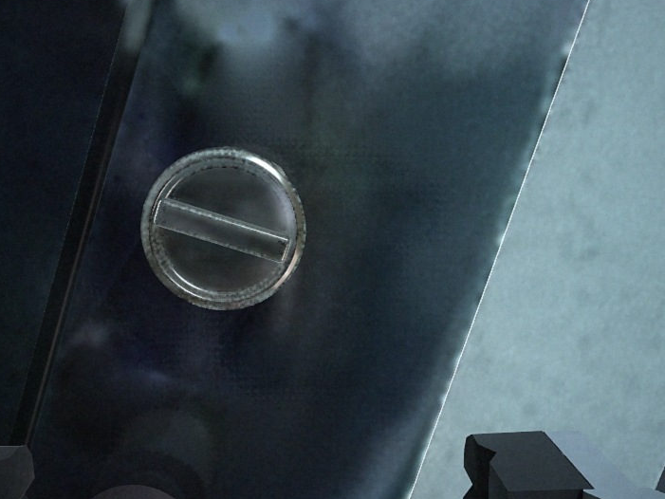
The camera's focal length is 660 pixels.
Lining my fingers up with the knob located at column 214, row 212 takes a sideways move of 13mm left.
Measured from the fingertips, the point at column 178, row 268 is 83mm away.
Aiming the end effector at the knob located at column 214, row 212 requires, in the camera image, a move up.
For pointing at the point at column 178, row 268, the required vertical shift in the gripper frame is up.
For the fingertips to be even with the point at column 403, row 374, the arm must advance 122mm.
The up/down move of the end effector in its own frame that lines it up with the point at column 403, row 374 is 31mm down.
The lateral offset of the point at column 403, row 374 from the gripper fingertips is 44mm right.
